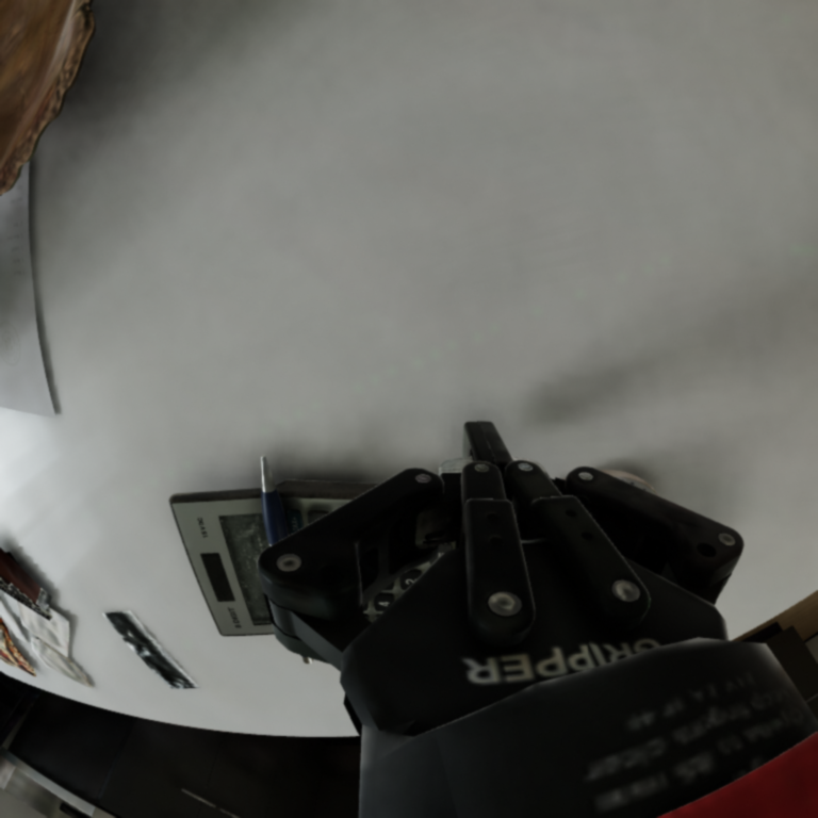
(1) Is it a move to the right to line the TCP up with the black strip @ (x=153, y=654)? Write 1 for yes and 0 for no.
Solution: 0
(2) how do i move the hand so it points straight at the surface at (x=693, y=391), left/right and up/down
Measure in cm. Reply in plain English.
Solution: To aim the arm at the surface at (x=693, y=391), jog it 11.1cm right and 2.0cm up.
(3) Where does the surface at (x=669, y=159) sit, left or right, with respect to the gripper? Reply in plain English.
Solution: To line up with the surface at (x=669, y=159), the gripper must shift right.
(4) how much to nudge the hand left or right for the surface at (x=158, y=447)
Measure in cm. Reply in plain English.
Solution: The TCP must translate sideways to align with the surface at (x=158, y=447), by 16.0cm left.
